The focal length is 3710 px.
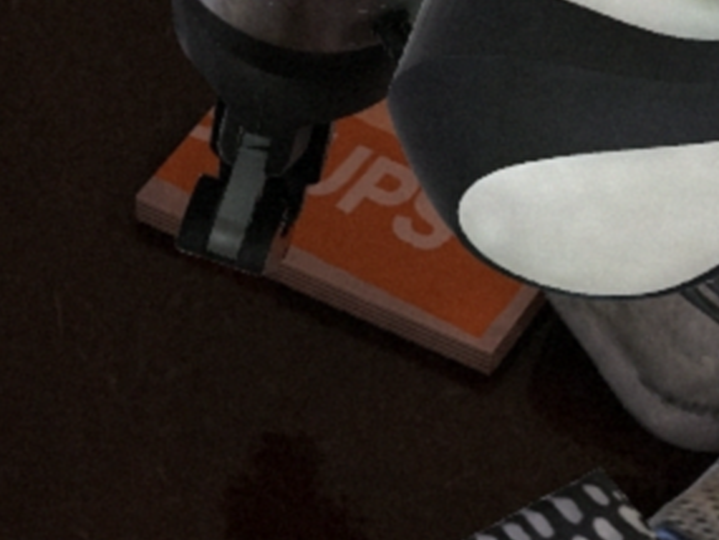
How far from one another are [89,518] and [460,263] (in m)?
0.157

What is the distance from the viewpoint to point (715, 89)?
0.832m

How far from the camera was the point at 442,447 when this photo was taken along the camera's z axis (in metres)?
1.211

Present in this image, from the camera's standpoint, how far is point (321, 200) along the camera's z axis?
126.7cm

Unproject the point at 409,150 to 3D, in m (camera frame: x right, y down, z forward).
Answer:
(0.012, -0.029, 0.890)

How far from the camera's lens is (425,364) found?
123.4 centimetres

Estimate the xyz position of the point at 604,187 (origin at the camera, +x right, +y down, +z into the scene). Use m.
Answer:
(0.056, -0.019, 0.856)

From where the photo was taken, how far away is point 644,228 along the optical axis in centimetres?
86.4

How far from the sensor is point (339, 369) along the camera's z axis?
1.232 m

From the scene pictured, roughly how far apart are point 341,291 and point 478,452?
0.076 metres

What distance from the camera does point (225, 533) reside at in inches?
46.69

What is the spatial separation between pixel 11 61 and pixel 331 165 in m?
0.128

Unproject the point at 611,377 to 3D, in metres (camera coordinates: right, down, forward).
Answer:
(0.083, 0.035, 1.214)

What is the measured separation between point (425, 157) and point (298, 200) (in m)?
0.251

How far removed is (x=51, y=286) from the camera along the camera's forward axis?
1.254 metres

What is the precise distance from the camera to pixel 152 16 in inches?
52.79
